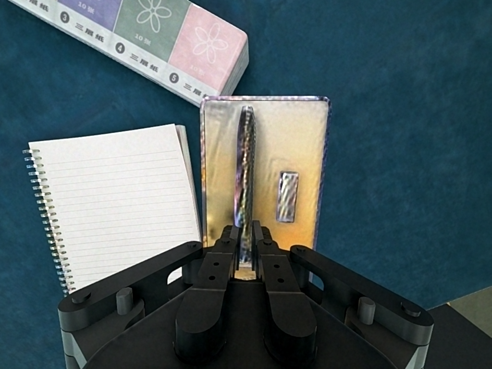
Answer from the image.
Please estimate how far the white spiral notebook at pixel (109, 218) lies ahead of the gripper tips along its pointing axis. Give it in cm. Tell me briefly.

The white spiral notebook: 7.7 cm.

how far is the white spiral notebook off the gripper centerline, left or right (cm)? Tell me briefly.

Something like 16.7 cm left.

